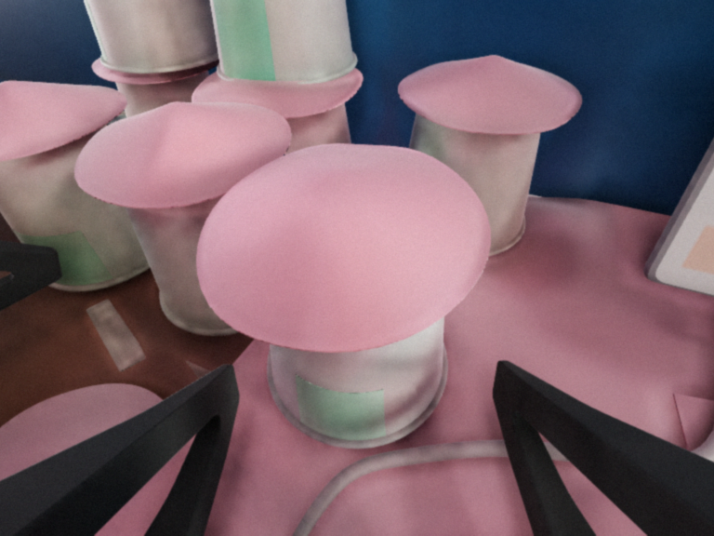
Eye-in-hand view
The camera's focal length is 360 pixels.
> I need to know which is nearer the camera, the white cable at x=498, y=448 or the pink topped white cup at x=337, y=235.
Looks like the pink topped white cup.
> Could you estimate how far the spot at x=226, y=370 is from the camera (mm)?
The spot at x=226, y=370 sits about 106 millimeters away.
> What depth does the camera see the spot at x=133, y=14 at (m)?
The spot at x=133, y=14 sits about 0.170 meters away.
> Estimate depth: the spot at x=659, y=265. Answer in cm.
That's 16.5 centimeters.
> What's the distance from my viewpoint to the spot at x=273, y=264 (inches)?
The spot at x=273, y=264 sits about 3.1 inches away.
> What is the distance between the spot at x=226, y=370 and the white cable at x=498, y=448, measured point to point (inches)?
About 3.5 inches, straight-line.
